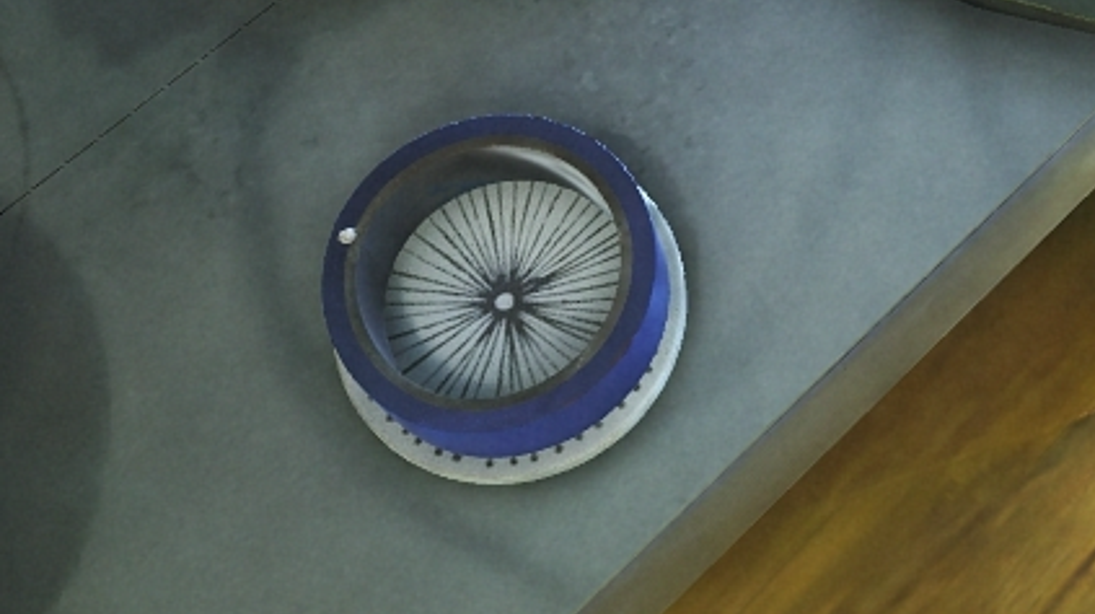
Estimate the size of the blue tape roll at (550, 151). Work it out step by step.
Real size ≈ 9.2 cm
Edge pixels: (344, 363), (649, 210)
Apparent size = √((649 − 344)² + (363 − 210)²) = 341 px
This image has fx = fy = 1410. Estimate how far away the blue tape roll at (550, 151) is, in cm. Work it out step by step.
Distance = focal length × real size / apparent size = 1410 × 9.2 / 341 = 38.0 cm
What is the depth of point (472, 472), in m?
0.39
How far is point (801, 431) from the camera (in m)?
0.42
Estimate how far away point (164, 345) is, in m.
0.42
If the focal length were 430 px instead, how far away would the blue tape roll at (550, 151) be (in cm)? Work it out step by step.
Distance = focal length × real size / apparent size = 430 × 9.2 / 341 = 11.6 cm
